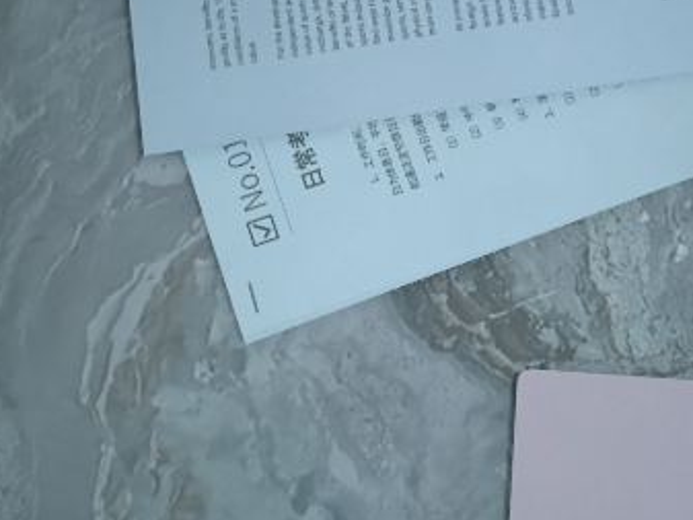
**Question:** Checking: how far is pixel 91,401 from my camera right now?
a: 0.208 m b: 0.421 m c: 0.103 m
**Answer:** b

**Question:** please estimate depth for pixel 447,428
a: 0.404 m b: 0.591 m
**Answer:** a

**Question:** Find the distance between pixel 91,401 and pixel 500,333.
a: 0.156 m b: 0.303 m
**Answer:** a

**Question:** what depth is pixel 128,214 at
a: 0.204 m b: 0.438 m
**Answer:** b

**Question:** Let me know the depth of pixel 500,333.
a: 0.188 m b: 0.411 m c: 0.902 m d: 1.976 m
**Answer:** b

